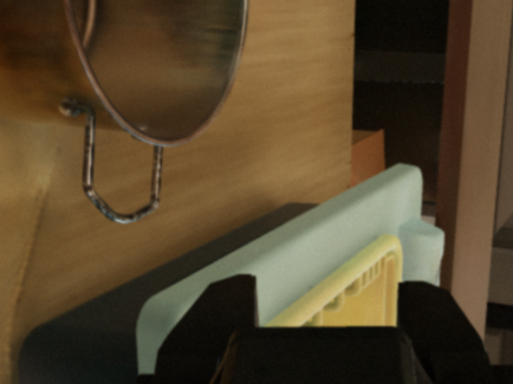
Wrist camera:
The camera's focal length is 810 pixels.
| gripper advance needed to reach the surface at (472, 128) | 39.6 cm |
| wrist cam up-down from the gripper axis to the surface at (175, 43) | 3.6 cm up |
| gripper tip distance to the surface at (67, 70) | 9.6 cm |
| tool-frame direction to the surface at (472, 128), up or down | down |
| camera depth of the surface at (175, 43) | 29.0 cm |
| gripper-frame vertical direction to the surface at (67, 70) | up |
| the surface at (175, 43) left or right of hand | left |
